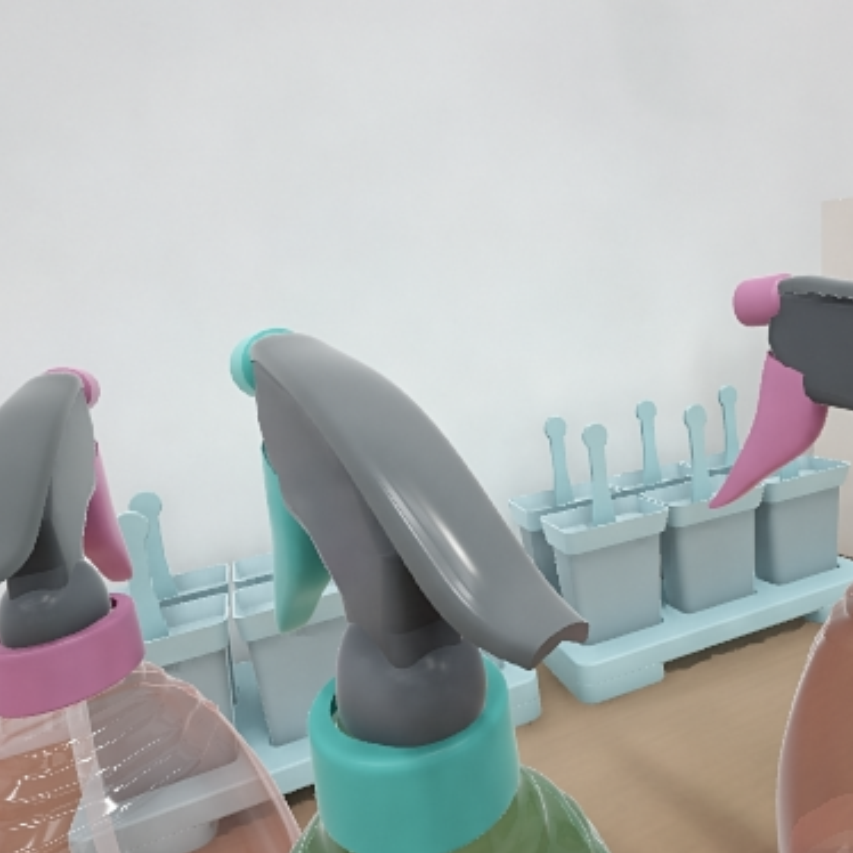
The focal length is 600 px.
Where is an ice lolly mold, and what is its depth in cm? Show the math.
Pixel: (605, 591)
Edges: (606, 547), (616, 638)
Size in the image = √((616 − 606)² + (638 − 547)²) = 92 px
Physical size ≈ 5.1 cm
Depth = focal length × physical size / size in the image = 600 × 5.1 / 92 = 33.3 cm
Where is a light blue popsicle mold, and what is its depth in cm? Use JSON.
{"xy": [644, 648], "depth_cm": 30.3}
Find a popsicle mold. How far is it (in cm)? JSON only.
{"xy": [635, 509], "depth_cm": 34.2}
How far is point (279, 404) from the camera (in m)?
0.099
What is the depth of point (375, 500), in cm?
6.9
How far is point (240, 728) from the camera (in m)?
0.278
